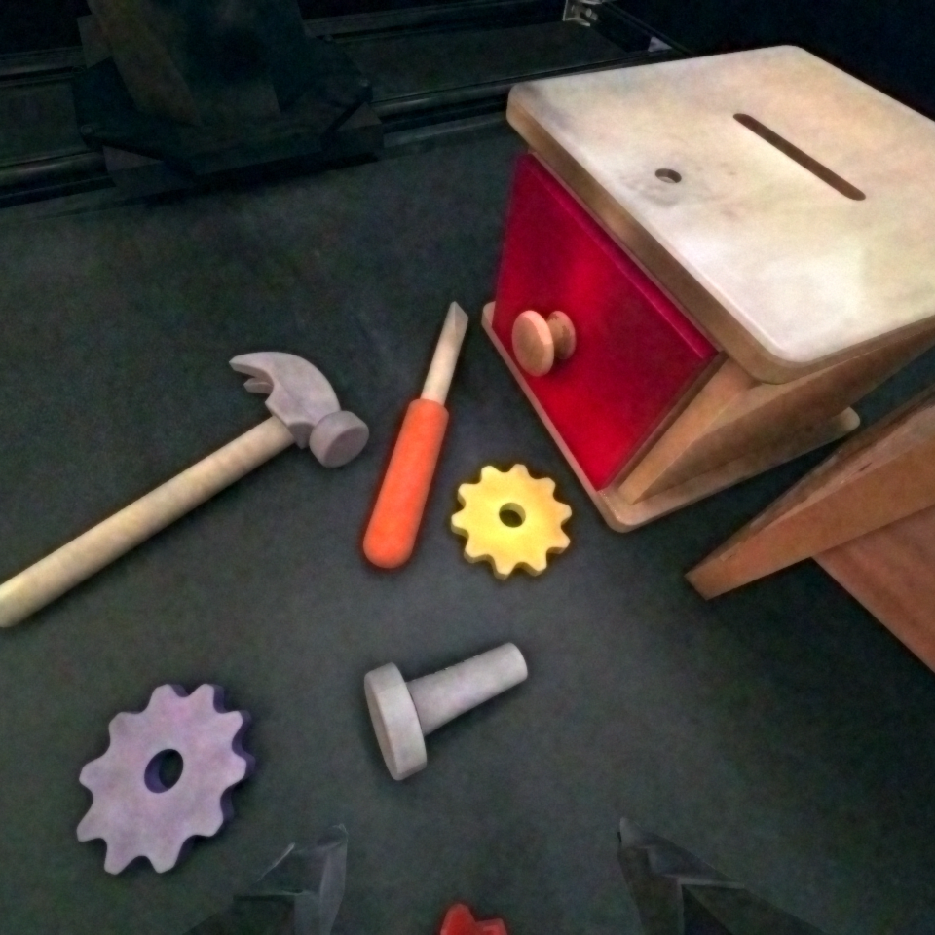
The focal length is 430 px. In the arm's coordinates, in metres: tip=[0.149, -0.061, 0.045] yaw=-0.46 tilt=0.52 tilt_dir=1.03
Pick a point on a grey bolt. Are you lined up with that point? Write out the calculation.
Grey bolt: at (422, 708)
Spot straight below the gripper: (466, 796)
Gap right in the image ≈ -0.016 m
Gap up in the image ≈ 0.026 m
Image right, in the arm's axes = (cos(yaw), sin(yaw)) = (cos(-0.46), sin(-0.46)) = (0.896, -0.444)
Image up, in the arm's axes = (-sin(yaw), cos(yaw)) = (0.444, 0.896)
Move = gap right × image right + gap up × image up = -0.016 × (0.896, -0.444) + 0.026 × (0.444, 0.896) = (-0.003, 0.030) m
Target = tip + move = (0.149, -0.061) + (-0.003, 0.030) = (0.146, -0.031) m
Distance to move = √((-0.003)² + 0.030²) = 0.030 m
Lined up (within 0.02 m)? 0.030 ≥ 0.02, so no
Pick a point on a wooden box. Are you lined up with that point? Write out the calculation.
Wooden box: at (745, 244)
Spot straight below the gripper: (466, 796)
Gap right in the image ≈ 0.073 m
Gap up in the image ≈ 0.142 m
Image right, in the arm's axes = (cos(yaw), sin(yaw)) = (cos(-0.46), sin(-0.46)) = (0.896, -0.444)
Image up, in the arm's axes = (-sin(yaw), cos(yaw)) = (0.444, 0.896)
Move = gap right × image right + gap up × image up = 0.073 × (0.896, -0.444) + 0.142 × (0.444, 0.896) = (0.128, 0.095) m
Target = tip + move = (0.149, -0.061) + (0.128, 0.095) = (0.277, 0.034) m
Distance to move = √(0.128² + 0.095²) = 0.159 m
Lined up (within 0.02 m)? 0.159 ≥ 0.02, so no
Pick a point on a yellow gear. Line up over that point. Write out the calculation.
Yellow gear: at (501, 550)
Spot straight below the gripper: (466, 796)
Gap right in the image ≈ 0.015 m
Gap up in the image ≈ 0.085 m
Image right, in the arm's axes = (cos(yaw), sin(yaw)) = (cos(-0.46), sin(-0.46)) = (0.896, -0.444)
Image up, in the arm's axes = (-sin(yaw), cos(yaw)) = (0.444, 0.896)
Move = gap right × image right + gap up × image up = 0.015 × (0.896, -0.444) + 0.085 × (0.444, 0.896) = (0.051, 0.070) m
Target = tip + move = (0.149, -0.061) + (0.051, 0.070) = (0.200, 0.009) m
Distance to move = √(0.051² + 0.070²) = 0.087 m
Lined up before moving (within 0.02 m)? 0.087 ≥ 0.02, so no
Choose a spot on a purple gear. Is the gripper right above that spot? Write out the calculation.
Purple gear: at (119, 779)
Spot straight below the gripper: (466, 796)
Gap right in the image ≈ -0.115 m
Gap up in the image ≈ 0.007 m
Image right, in the arm's axes = (cos(yaw), sin(yaw)) = (cos(-0.46), sin(-0.46)) = (0.896, -0.444)
Image up, in the arm's axes = (-sin(yaw), cos(yaw)) = (0.444, 0.896)
Move = gap right × image right + gap up × image up = -0.115 × (0.896, -0.444) + 0.007 × (0.444, 0.896) = (-0.100, 0.057) m
Target = tip + move = (0.149, -0.061) + (-0.100, 0.057) = (0.049, -0.004) m
Distance to move = √((-0.100)² + 0.057²) = 0.115 m
Lined up (within 0.02 m)? 0.115 ≥ 0.02, so no
